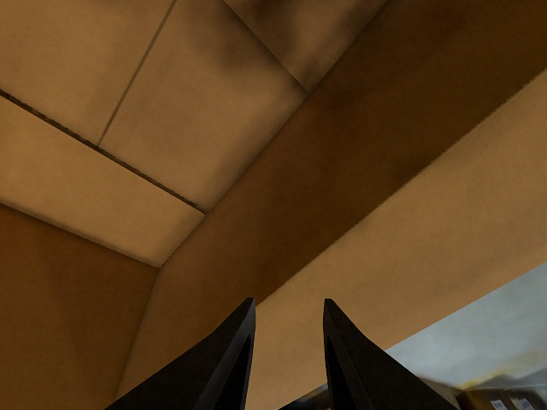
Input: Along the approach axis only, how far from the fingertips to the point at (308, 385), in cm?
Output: Around 10.0 centimetres.
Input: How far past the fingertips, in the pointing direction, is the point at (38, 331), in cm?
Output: Around 13.4 centimetres.
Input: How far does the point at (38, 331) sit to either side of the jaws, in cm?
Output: Left by 29.2 centimetres.
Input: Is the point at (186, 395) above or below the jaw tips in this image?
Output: Below.
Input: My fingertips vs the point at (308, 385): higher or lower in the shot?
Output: Higher.
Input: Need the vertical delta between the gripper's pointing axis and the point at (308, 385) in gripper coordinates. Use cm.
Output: Down by 20.9 centimetres.
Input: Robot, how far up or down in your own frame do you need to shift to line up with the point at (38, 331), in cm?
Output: Down by 15.7 centimetres.
